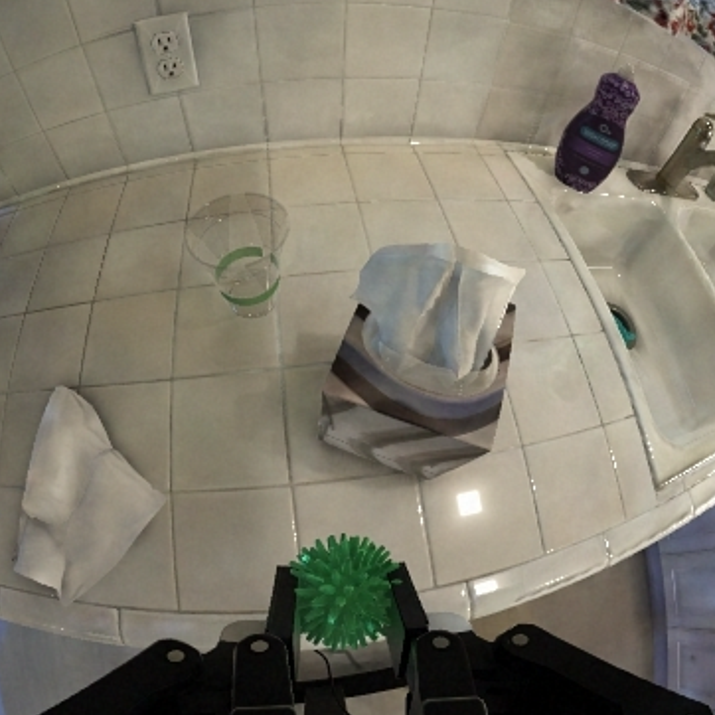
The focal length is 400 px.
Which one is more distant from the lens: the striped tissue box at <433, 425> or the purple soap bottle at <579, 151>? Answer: the purple soap bottle
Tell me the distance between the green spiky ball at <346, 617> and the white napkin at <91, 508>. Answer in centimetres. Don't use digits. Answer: thirty-two centimetres
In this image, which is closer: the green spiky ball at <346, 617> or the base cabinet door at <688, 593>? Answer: the green spiky ball
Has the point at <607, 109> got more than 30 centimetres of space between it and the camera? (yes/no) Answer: yes
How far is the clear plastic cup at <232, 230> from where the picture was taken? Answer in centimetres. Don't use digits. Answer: thirty-six centimetres
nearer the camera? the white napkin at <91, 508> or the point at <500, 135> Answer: the white napkin at <91, 508>
